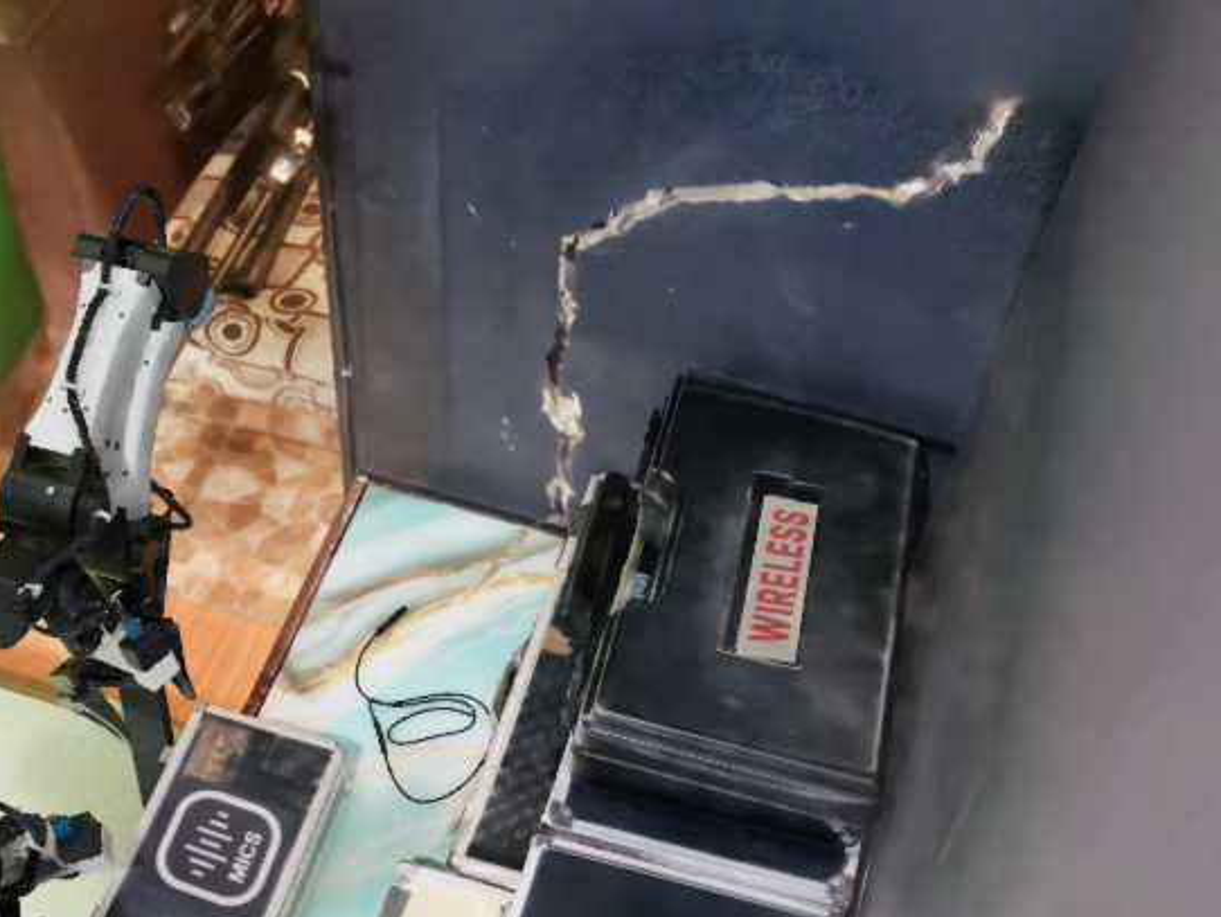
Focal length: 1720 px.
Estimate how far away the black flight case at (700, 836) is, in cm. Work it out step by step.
Physical size ≈ 25.5 cm
Edges: (552, 786), (853, 889)
Apparent size = √((853 − 552)² + (889 − 786)²) = 318 px
Depth = focal length × physical size ÷ apparent size = 1720 × 25.5 ÷ 318 = 137.9 cm
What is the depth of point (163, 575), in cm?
179.7
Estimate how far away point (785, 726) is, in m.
1.359
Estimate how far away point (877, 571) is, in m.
1.467
